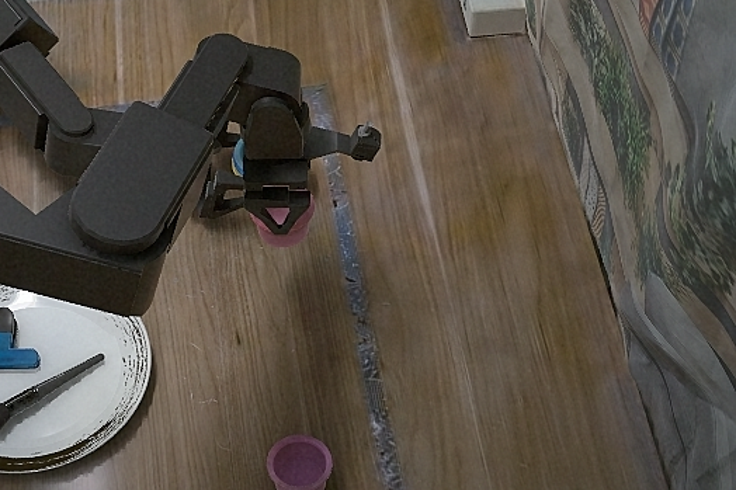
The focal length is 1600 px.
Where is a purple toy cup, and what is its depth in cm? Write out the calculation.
Pixel: (288, 461)
Edges: (266, 462), (332, 462)
Span in pixels = 332 - 266 = 66 px
Physical span: about 6.5 cm
Distance = focal length * physical span / span in pixels = 1600 * 6.5 / 66 = 157.6 cm
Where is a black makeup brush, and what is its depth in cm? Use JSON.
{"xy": [13, 406], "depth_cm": 167.6}
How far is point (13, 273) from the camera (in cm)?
135.9
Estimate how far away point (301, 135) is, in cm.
157.4
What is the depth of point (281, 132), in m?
1.568
